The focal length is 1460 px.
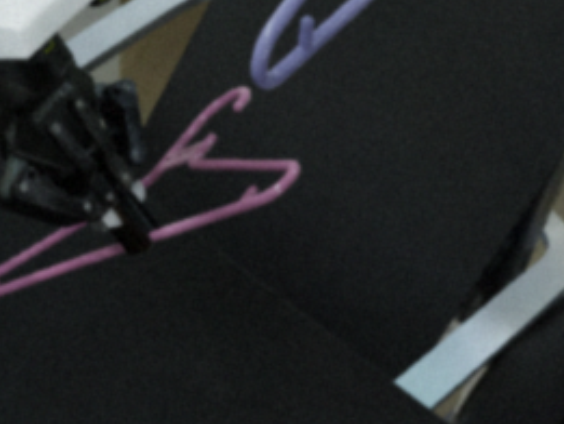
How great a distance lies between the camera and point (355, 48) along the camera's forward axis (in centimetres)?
150.2

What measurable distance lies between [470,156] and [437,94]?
0.238ft

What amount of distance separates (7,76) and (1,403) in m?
0.36

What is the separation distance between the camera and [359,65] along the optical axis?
1499mm

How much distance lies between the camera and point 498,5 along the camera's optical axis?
1.41 metres

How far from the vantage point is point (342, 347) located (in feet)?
4.01

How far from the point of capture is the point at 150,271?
126.1cm

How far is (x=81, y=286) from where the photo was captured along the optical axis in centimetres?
124.4

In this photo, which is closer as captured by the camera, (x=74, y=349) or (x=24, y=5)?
(x=24, y=5)

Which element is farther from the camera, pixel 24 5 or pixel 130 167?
pixel 130 167

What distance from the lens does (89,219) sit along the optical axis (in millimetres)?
925

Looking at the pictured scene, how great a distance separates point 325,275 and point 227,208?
2.101 feet

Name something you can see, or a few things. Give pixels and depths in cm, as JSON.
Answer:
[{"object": "pink hanger", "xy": [238, 165], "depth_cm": 95.8}, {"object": "purple hanger", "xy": [290, 61], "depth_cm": 61.5}]

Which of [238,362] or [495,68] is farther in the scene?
[495,68]

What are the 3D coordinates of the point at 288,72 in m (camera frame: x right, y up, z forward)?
(0.003, 0.059, 0.614)

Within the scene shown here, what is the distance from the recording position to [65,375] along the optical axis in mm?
1180

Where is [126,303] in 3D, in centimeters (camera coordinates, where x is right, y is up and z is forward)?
(-13.2, -7.8, 123.5)

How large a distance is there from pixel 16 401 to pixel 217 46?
0.58 meters
